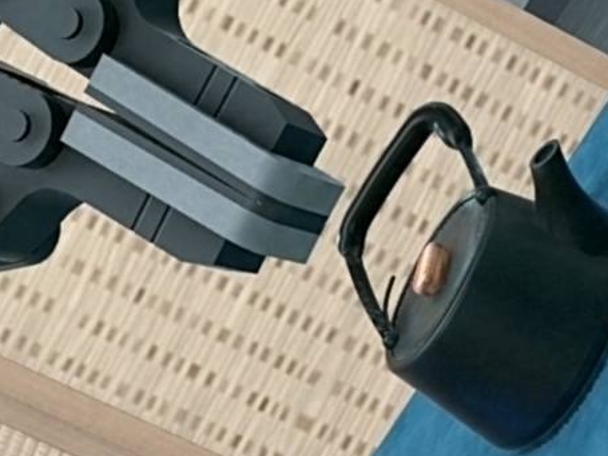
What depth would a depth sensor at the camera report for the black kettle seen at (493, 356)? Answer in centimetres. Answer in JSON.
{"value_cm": 57}
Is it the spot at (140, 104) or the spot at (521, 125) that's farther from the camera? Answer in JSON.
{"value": "spot at (521, 125)"}
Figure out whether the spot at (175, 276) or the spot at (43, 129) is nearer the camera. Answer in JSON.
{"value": "spot at (43, 129)"}
